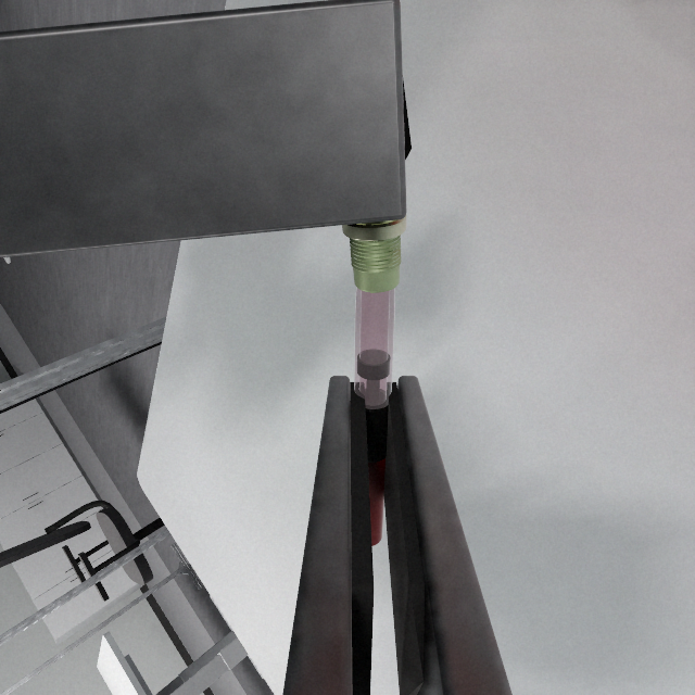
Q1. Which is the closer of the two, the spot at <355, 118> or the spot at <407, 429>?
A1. spot at <355, 118>

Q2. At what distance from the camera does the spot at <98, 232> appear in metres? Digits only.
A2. 0.087

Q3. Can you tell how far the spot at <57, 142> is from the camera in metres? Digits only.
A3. 0.080

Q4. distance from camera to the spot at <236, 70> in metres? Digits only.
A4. 0.077

